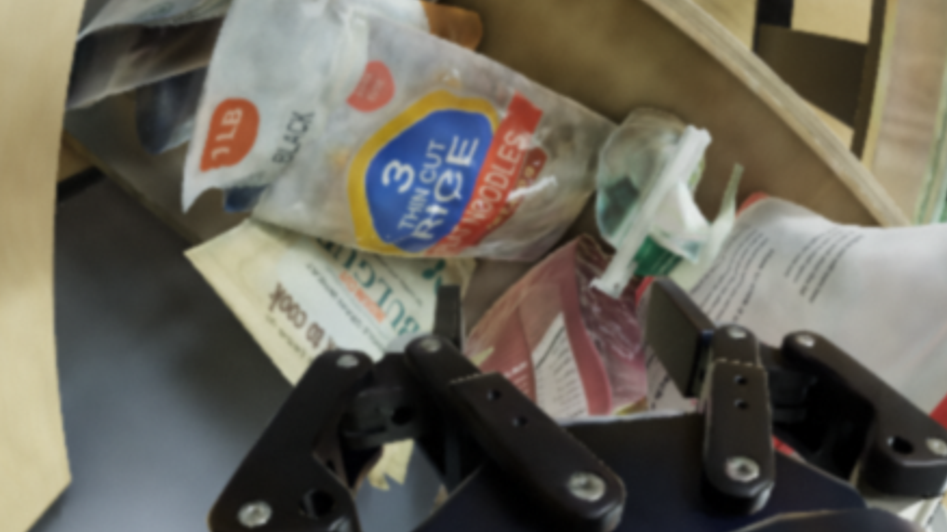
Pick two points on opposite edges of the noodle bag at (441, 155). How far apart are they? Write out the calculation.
True span ~ 12.3 cm
Edges: (402, 255), (482, 55)
Span in the image = sqrt((482 - 402)**2 + (255 - 55)**2) = 215 px
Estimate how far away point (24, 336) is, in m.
0.128
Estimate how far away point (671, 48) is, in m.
0.315
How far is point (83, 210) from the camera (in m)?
0.361
